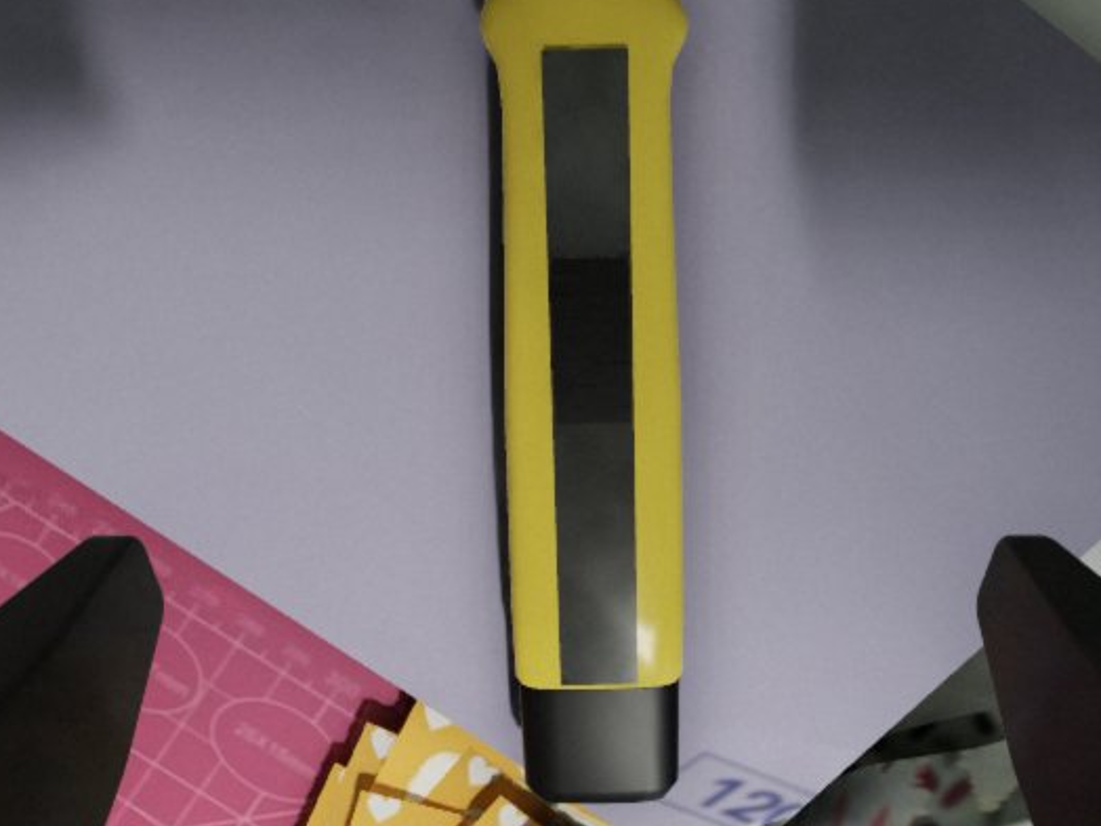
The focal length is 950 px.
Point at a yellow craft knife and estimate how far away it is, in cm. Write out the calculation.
Pixel: (604, 15)
Opposite edges: (504, 236), (674, 236)
Size in the image = 674 - 504 = 170 px
True size ≈ 2.2 cm
Distance from the camera = focal length · true size / size in the image = 950 · 2.2 / 170 = 12.3 cm
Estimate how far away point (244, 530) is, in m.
0.145
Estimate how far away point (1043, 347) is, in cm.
13.9
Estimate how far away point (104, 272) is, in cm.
13.8
